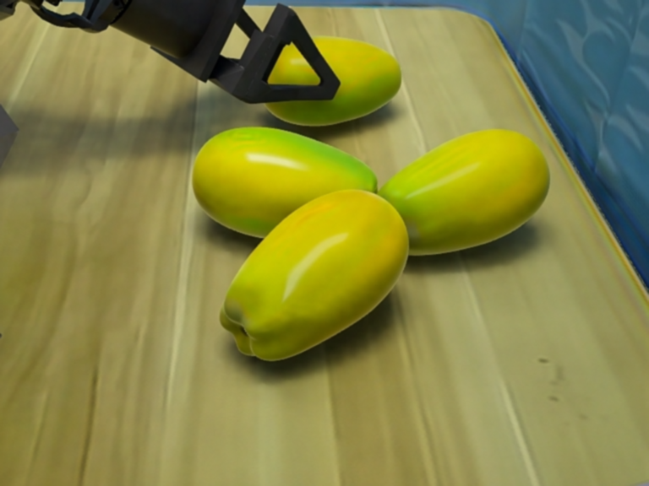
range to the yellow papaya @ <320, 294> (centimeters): 45.0
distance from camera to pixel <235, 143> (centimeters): 53.6
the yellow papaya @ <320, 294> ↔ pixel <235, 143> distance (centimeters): 13.0
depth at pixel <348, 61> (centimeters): 66.2
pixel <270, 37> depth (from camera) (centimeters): 58.7
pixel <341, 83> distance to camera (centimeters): 65.9
